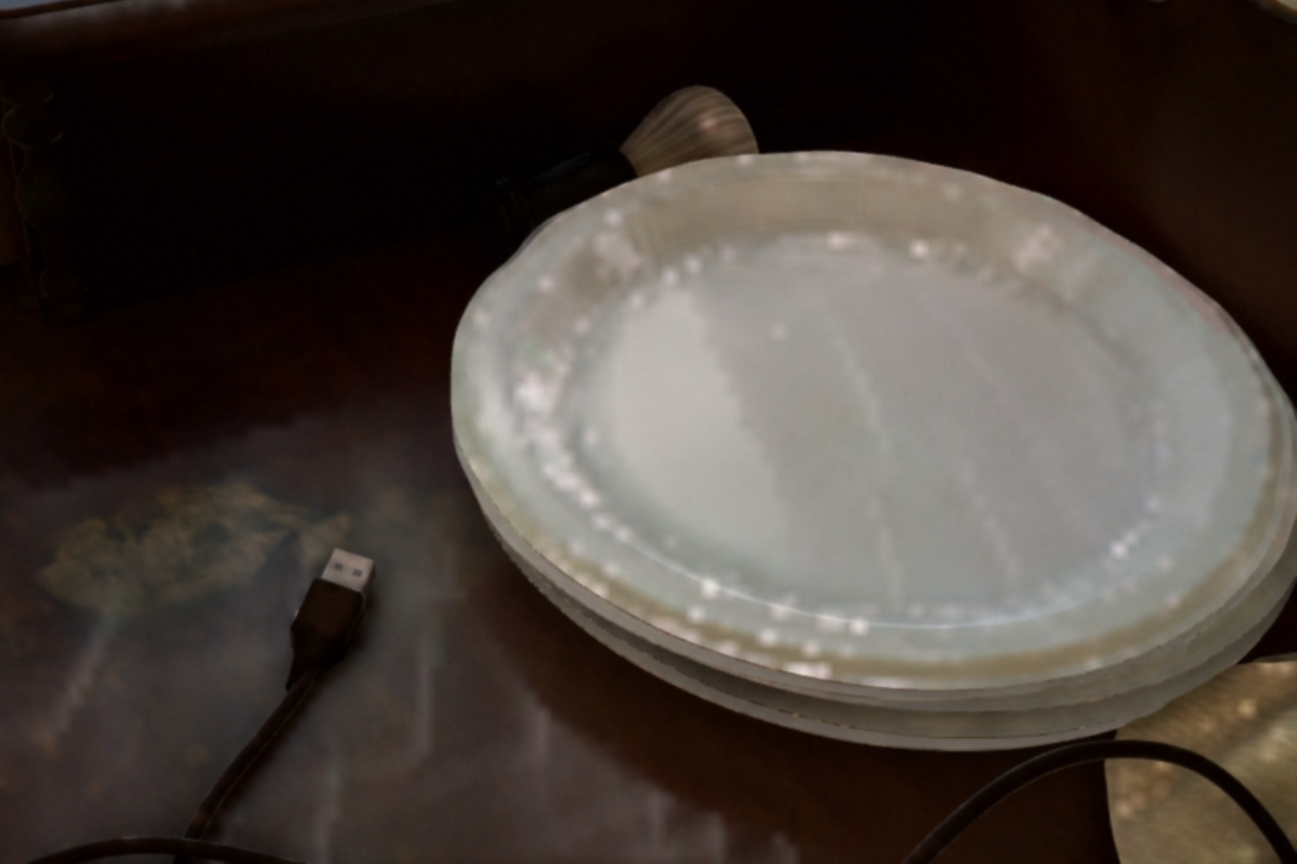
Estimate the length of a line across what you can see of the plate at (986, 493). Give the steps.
Physical size ≈ 24.6 cm
Edge pixels: (455, 338), (1284, 503)
Size in the image = √((1284 − 455)² + (503 − 338)²) = 845 px
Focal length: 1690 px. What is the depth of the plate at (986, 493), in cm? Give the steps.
Depth = focal length × physical size ÷ size in the image = 1690 × 24.6 ÷ 845 = 49.2 cm
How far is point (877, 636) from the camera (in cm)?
43.2
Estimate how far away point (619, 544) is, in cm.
45.9
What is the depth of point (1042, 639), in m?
0.432
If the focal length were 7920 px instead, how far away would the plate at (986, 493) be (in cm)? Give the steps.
Depth = focal length × physical size ÷ size in the image = 7920 × 24.6 ÷ 845 = 230.6 cm
